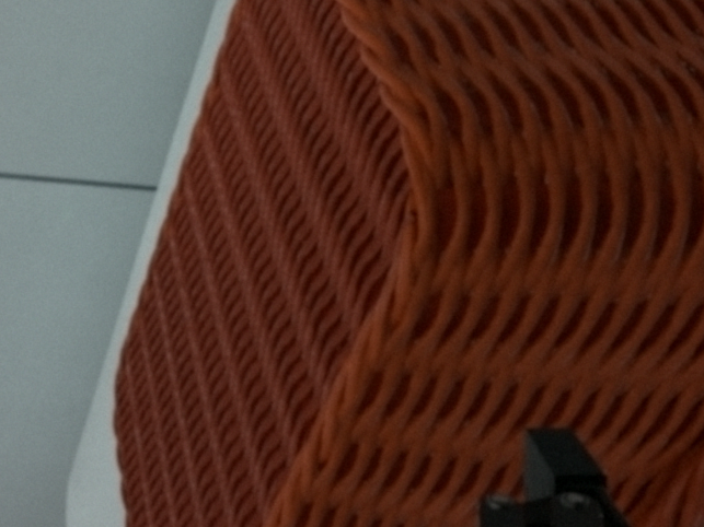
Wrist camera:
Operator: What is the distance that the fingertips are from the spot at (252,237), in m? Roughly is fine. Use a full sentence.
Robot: The spot at (252,237) sits 0.14 m from the gripper's fingertips.
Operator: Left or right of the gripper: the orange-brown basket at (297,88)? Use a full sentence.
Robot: Relative to my fingers, the orange-brown basket is on my left.
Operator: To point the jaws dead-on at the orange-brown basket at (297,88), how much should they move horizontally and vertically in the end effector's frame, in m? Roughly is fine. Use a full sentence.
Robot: To center the orange-brown basket at (297,88) on the tool axis, the gripper moves 0.06 m left and 0.06 m up.
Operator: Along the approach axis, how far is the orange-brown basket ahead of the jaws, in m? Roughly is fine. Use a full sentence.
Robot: Along the tool axis, the orange-brown basket sits beyond the tool tip by 0.10 m.
